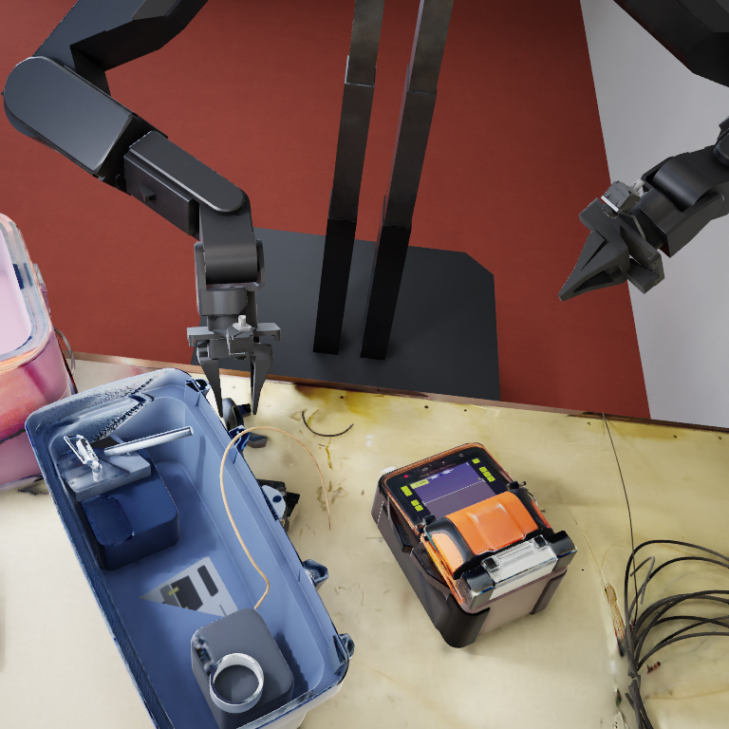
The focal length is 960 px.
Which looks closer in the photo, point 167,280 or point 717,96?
point 717,96

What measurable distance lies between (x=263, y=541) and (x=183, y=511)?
6.38 inches

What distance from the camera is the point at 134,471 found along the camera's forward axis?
1005 mm

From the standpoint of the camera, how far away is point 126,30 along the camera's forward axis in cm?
112.7

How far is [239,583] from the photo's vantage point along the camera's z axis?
3.346ft

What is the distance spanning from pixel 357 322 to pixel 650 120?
1.051m

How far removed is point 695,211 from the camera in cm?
101.7

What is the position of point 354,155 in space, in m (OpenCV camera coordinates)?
(-0.016, -0.333, 1.527)

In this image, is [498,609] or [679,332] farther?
[679,332]

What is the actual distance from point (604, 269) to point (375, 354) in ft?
2.926

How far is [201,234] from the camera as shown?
1.075 meters

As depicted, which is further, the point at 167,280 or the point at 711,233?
the point at 167,280

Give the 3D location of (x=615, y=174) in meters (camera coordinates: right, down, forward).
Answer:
(0.711, -0.539, 2.717)

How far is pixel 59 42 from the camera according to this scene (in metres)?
1.126

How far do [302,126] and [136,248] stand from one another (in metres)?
0.676

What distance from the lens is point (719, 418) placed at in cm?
183.7

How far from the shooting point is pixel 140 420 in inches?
41.01
